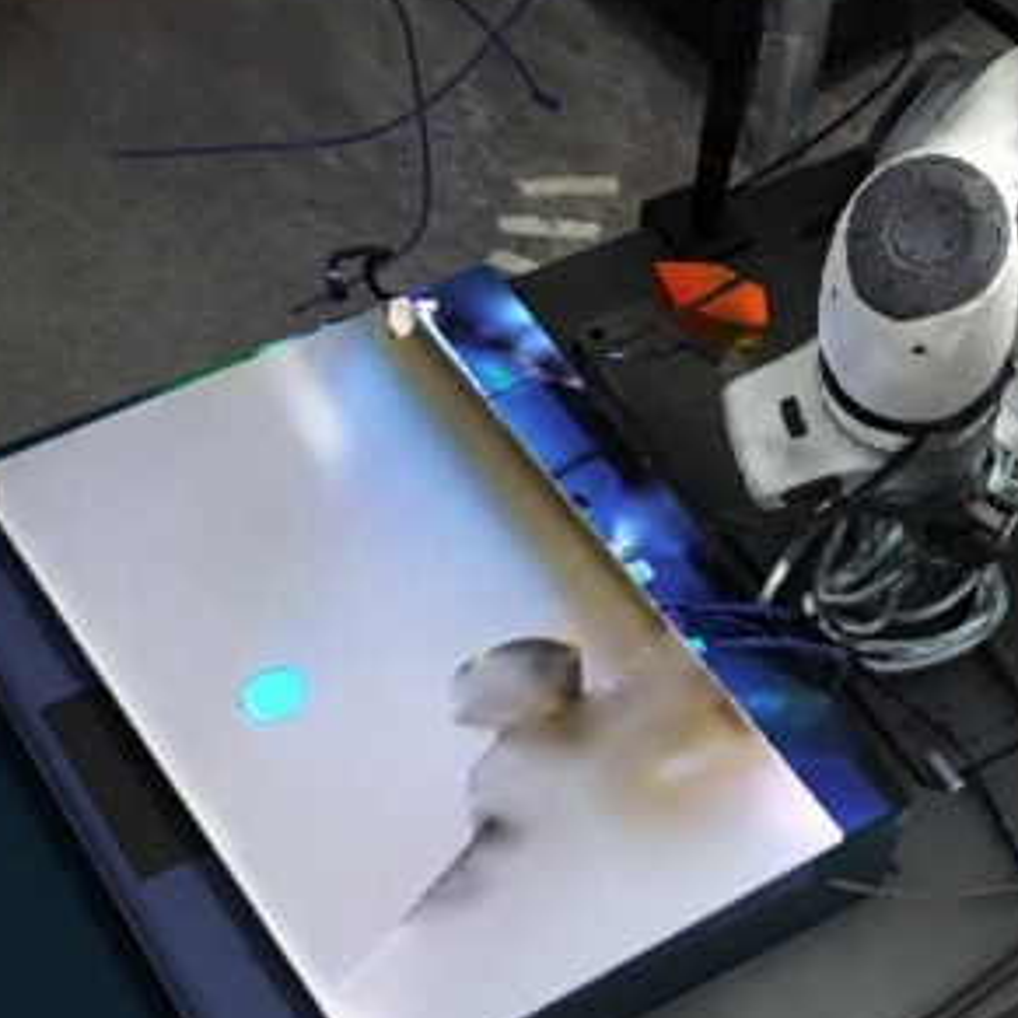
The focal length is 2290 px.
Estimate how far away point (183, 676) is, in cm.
108.6
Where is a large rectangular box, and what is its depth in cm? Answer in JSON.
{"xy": [327, 631], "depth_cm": 110.8}
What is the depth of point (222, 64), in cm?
260.7
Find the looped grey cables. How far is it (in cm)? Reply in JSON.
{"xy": [876, 547], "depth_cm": 130.1}
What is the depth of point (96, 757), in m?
1.076
